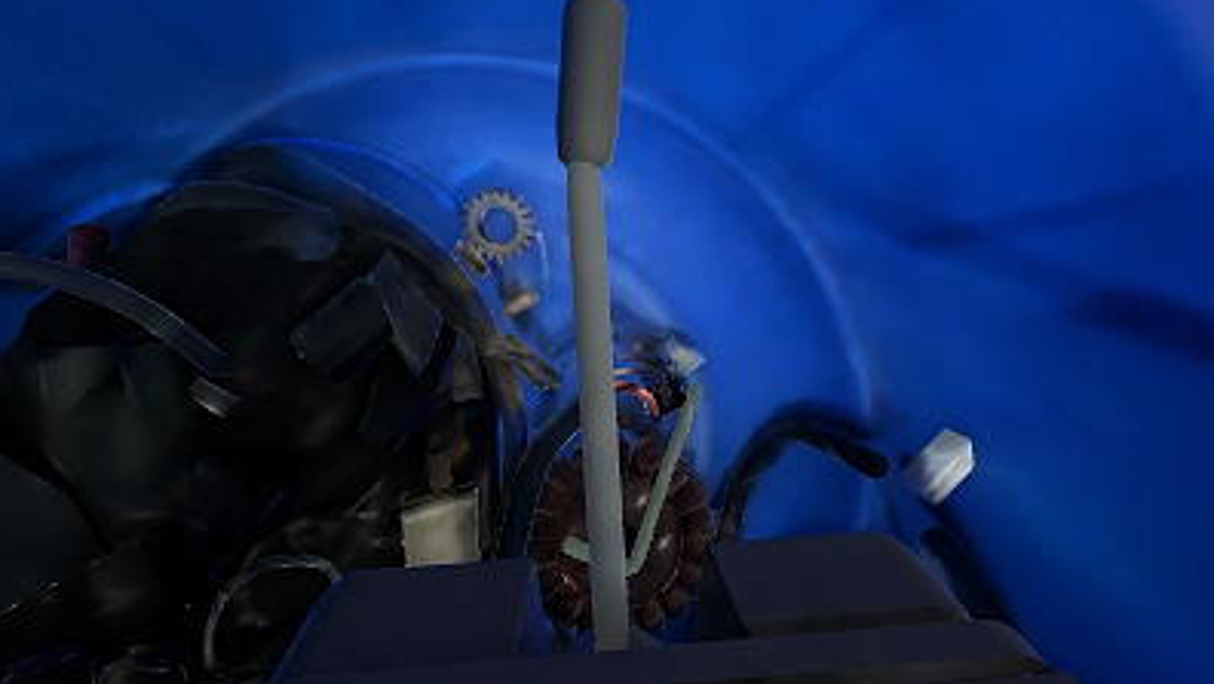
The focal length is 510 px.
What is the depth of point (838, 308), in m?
0.253
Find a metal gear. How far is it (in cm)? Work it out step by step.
Position in the image: (479, 240)
Opposite edges: (475, 193), (526, 254)
Size in pixels = √((526 − 475)² + (254 − 193)²) = 80 px
Real size ≈ 4.5 cm
Distance from the camera = focal length × real size / size in pixels = 510 × 4.5 / 80 = 28.7 cm
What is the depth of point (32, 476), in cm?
14.2
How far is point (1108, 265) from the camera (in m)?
0.147
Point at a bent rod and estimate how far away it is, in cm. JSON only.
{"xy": [642, 544], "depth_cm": 26.6}
